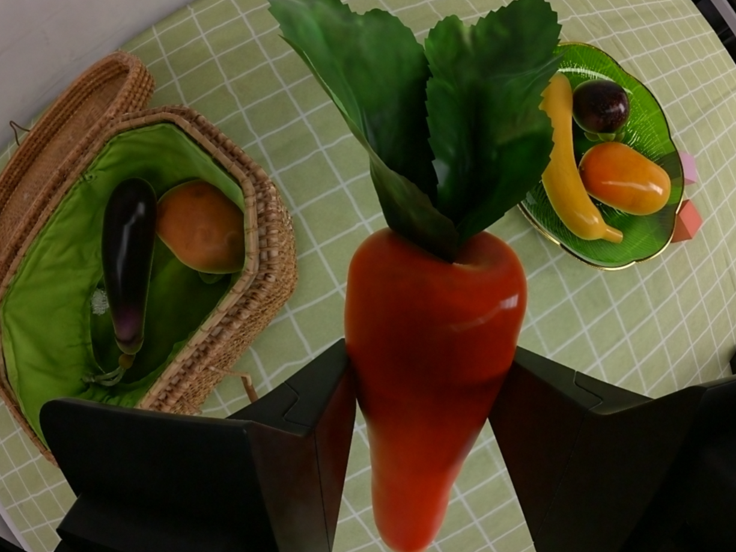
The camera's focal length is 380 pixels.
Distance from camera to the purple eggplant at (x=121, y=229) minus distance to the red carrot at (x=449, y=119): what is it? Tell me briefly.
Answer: About 0.160 m.
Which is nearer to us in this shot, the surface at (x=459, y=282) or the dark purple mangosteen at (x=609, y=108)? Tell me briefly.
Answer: The surface at (x=459, y=282).
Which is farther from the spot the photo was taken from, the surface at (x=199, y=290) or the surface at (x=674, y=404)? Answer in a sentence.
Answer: That would be the surface at (x=199, y=290).
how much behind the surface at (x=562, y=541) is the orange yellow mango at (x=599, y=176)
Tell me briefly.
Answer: Approximately 0.243 m.
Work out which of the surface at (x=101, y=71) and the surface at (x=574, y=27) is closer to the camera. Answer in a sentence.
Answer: It looks like the surface at (x=101, y=71) is nearer.
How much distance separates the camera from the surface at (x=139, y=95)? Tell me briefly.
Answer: 0.249 m or so.
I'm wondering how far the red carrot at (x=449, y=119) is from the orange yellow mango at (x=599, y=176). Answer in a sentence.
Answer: They're about 0.301 m apart.
